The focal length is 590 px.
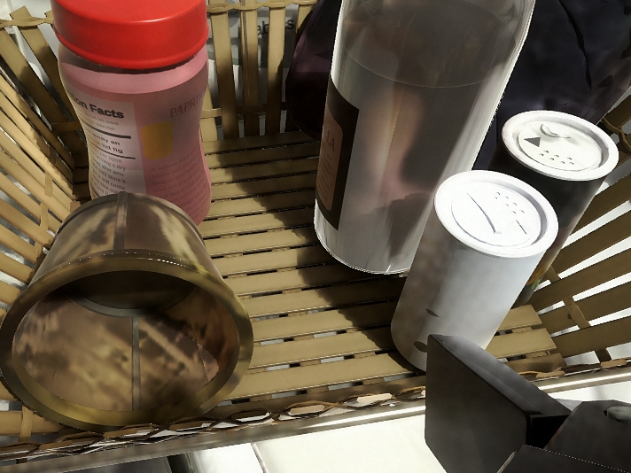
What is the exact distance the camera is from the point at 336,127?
0.251 meters

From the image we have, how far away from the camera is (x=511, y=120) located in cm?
24.9

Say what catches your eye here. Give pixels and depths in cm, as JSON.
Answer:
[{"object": "brown container", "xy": [136, 341], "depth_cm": 25.4}, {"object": "small white capped container", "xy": [470, 212], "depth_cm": 21.6}, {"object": "basket", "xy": [298, 411], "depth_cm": 17.1}, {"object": "clear bottle", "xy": [432, 74], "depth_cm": 21.1}]

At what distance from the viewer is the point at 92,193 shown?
290mm

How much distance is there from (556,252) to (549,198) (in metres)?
0.039

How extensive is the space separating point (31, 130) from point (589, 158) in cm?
27.1

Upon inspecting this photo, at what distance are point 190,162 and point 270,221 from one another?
63 mm

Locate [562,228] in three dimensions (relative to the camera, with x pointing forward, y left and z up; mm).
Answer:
(250, -96, 3)

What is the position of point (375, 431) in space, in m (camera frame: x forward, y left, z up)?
(0.264, -0.025, -0.085)

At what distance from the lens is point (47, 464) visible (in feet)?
0.468

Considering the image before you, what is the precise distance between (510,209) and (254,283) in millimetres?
128

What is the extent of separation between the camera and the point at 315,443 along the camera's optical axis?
0.258m

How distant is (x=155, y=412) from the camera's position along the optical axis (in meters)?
0.234

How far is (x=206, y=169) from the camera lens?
30.0 cm

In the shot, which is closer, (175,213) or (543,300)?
(175,213)

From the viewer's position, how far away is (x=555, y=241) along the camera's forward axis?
0.841 ft

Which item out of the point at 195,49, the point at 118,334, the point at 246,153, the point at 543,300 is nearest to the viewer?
the point at 195,49
